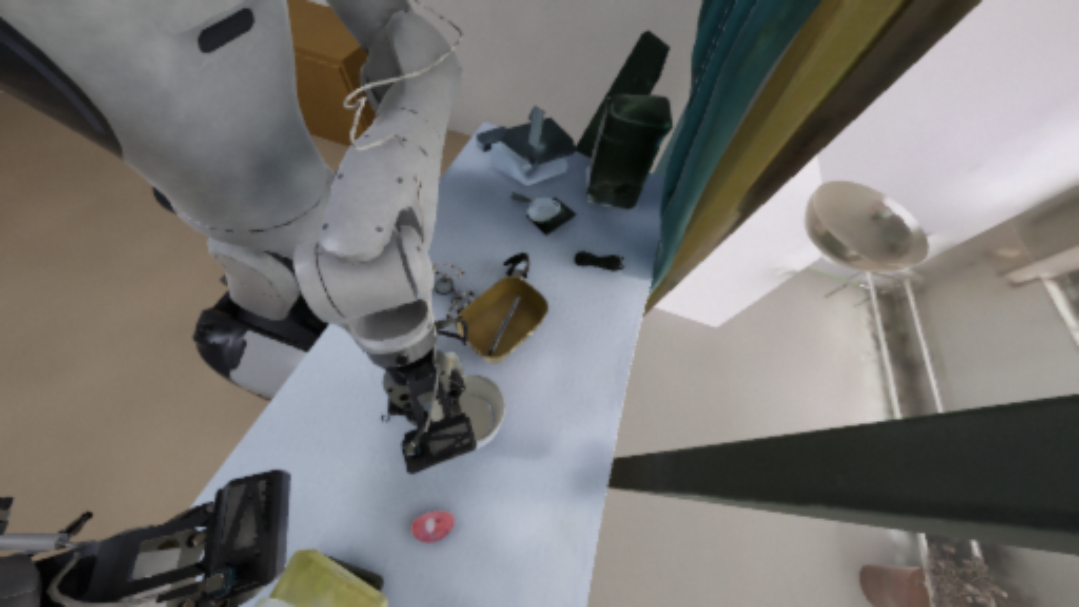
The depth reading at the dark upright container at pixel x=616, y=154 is 716 millimetres.
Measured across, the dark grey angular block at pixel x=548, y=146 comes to 124 millimetres.
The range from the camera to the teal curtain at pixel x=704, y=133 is 449 millimetres.
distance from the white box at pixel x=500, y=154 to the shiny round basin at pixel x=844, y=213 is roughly 1182 millimetres
